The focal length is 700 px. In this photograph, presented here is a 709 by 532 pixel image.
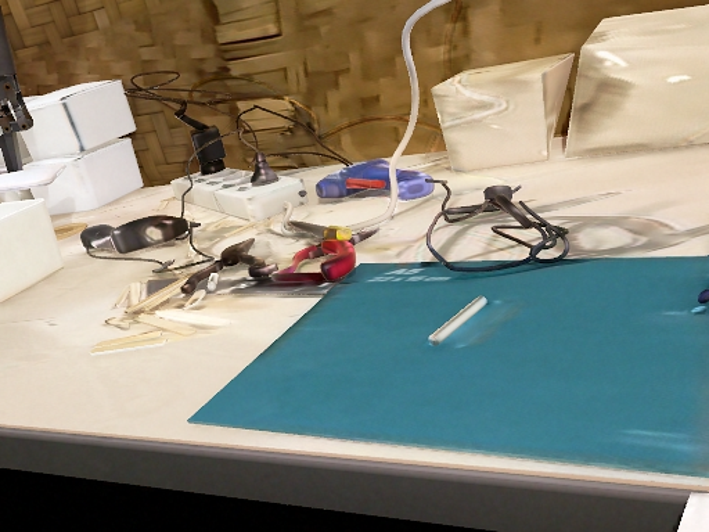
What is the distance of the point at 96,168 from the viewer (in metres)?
1.033

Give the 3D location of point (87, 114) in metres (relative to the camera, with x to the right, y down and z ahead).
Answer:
(-0.383, -0.218, 1.013)

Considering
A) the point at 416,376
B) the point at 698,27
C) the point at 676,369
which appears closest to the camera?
the point at 676,369

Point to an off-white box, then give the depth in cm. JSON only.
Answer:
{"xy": [508, 96], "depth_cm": 75.0}

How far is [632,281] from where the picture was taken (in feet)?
1.449

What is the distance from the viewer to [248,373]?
0.436m

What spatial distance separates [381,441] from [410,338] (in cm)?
10.3

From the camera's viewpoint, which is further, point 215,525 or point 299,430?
point 215,525

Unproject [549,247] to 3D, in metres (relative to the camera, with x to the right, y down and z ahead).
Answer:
(0.141, -0.014, 0.512)

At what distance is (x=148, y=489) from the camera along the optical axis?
4.980ft

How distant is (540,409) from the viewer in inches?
13.24

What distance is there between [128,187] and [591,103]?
0.703m

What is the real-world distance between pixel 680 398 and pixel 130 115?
37.83 inches

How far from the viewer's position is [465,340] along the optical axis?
41.7cm

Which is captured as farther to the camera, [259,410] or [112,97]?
[112,97]

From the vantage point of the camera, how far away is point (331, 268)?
539 mm

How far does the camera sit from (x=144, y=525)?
4.998ft

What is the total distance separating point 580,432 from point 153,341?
1.054 feet

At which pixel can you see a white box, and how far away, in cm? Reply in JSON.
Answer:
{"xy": [51, 137], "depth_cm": 101.6}
